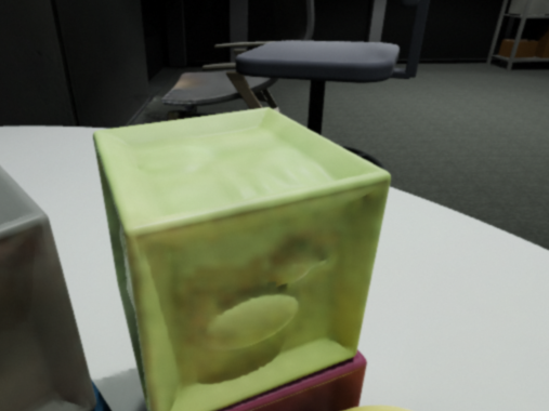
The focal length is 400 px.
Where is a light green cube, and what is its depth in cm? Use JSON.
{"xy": [279, 226], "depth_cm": 7.9}
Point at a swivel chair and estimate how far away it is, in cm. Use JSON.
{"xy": [292, 61], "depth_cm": 109.4}
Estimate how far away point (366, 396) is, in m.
0.15
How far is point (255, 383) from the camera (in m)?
0.09
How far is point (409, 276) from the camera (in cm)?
21.4
